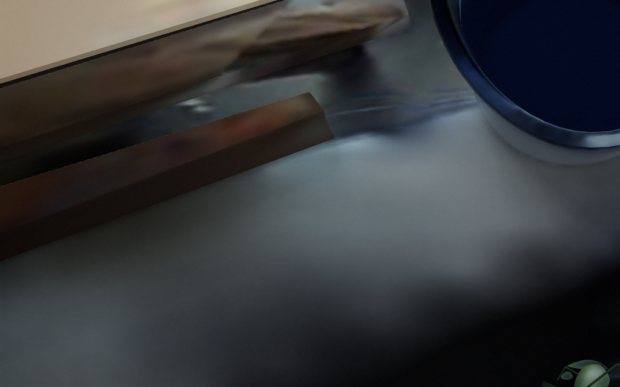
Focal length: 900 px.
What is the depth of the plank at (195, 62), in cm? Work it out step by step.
Actual size: about 10.0 cm
Edges: (185, 30), (206, 94)
Apparent size = sqrt((206 - 185)^2 + (94 - 30)^2) = 67 px
Depth = focal length * actual size / apparent size = 900 * 10.0 / 67 = 134.3 cm
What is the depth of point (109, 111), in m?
1.351
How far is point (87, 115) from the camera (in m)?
1.356
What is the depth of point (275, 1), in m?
1.384
